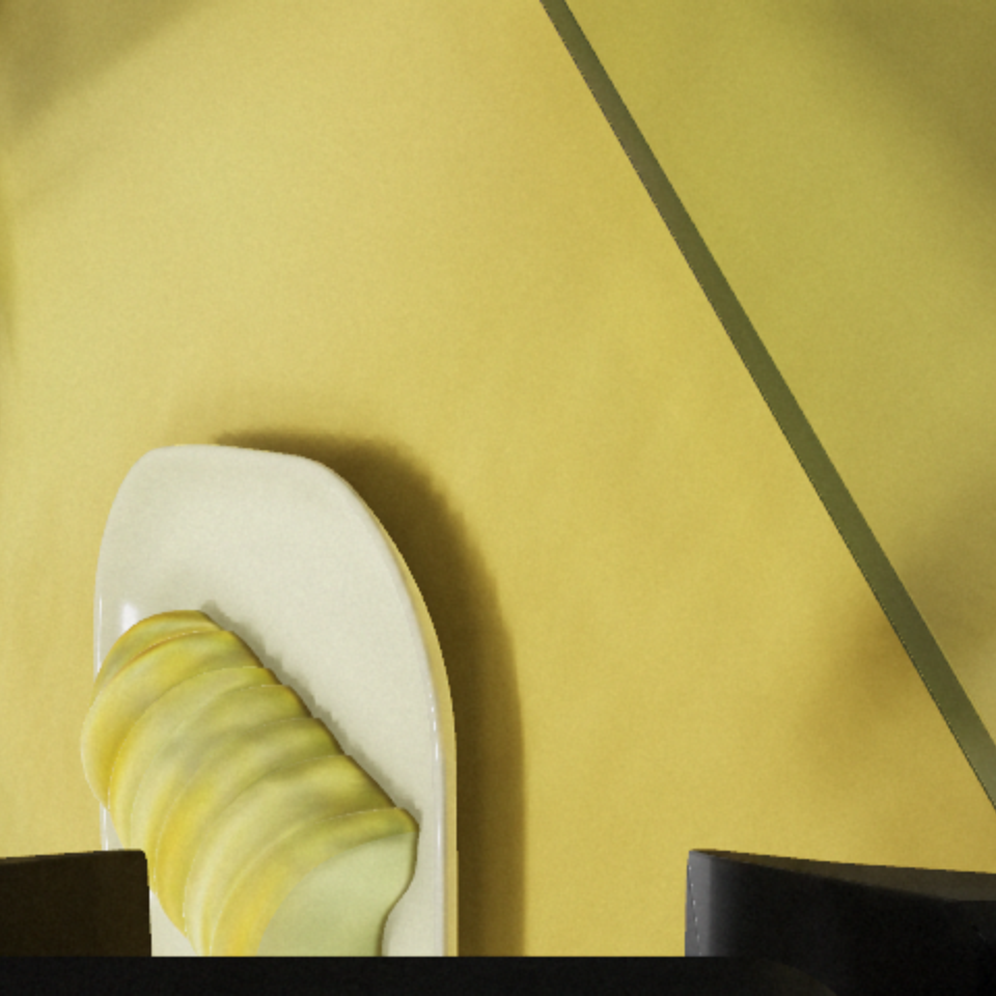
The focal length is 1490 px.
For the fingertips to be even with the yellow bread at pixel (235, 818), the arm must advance 12.0 centimetres.
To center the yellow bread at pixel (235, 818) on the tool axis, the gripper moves 4.1 centimetres to the left and 3.8 centimetres down.
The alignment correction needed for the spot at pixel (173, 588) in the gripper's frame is 6.9 centimetres to the left and 1.4 centimetres down.
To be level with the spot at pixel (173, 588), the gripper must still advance 19.7 centimetres.
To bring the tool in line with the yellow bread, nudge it left.
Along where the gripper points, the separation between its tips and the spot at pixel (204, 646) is 16.2 centimetres.
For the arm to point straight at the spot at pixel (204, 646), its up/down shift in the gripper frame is 1.8 centimetres down.
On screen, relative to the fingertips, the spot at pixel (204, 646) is higher.
